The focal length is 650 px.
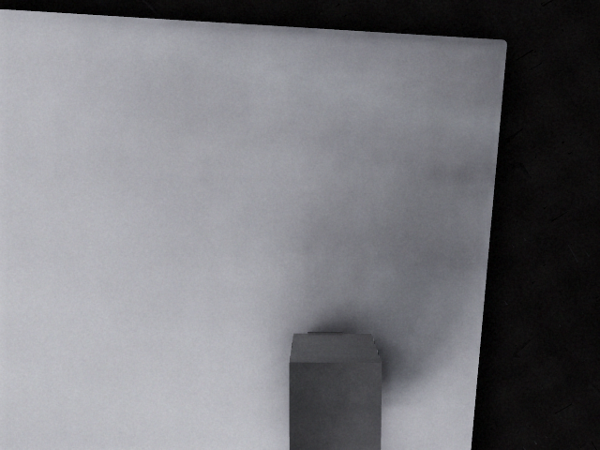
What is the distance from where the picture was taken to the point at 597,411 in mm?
120

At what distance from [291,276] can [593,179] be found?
0.057m

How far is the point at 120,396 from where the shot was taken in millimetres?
115

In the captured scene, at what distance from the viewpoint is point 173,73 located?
0.362 ft

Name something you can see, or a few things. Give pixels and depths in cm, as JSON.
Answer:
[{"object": "grey small block", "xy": [339, 380], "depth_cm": 8.7}]

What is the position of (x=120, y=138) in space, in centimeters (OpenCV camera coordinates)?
(-3.1, -1.5, 11.1)

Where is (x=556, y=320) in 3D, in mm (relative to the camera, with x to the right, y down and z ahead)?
(47, 17, 119)

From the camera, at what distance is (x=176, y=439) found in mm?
115

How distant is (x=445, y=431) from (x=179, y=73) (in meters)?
0.077

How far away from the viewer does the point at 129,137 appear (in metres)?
0.111

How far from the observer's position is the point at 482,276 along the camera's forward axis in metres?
0.112

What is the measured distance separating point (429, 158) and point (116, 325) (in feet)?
0.201

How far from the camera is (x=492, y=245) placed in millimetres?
118

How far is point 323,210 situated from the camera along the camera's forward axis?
11.2 centimetres
